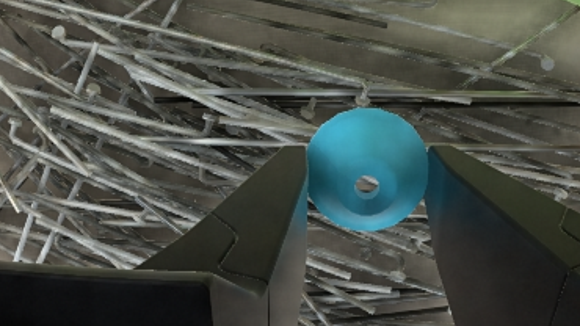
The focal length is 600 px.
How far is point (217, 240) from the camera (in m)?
0.068
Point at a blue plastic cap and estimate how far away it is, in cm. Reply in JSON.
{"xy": [400, 155], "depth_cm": 10.1}
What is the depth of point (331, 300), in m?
0.225
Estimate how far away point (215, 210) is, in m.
0.076
